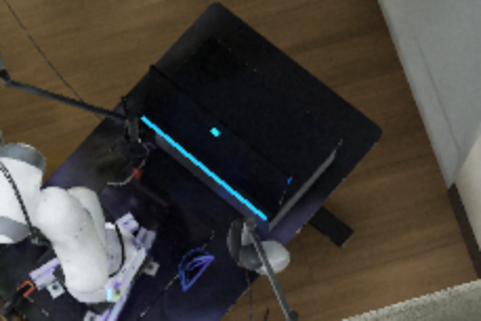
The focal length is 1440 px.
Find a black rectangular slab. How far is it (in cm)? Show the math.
Location: (206, 122)
Opposite edges: (173, 75), (306, 181)
Apparent size = sqrt((306 - 173)^2 + (181 - 75)^2) = 170 px
Real size ≈ 45.0 cm
Depth = focal length * real size / apparent size = 1440 * 45.0 / 170 = 381.2 cm
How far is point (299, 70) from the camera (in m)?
3.913
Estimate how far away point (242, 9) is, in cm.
474.0
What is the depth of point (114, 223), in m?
3.654
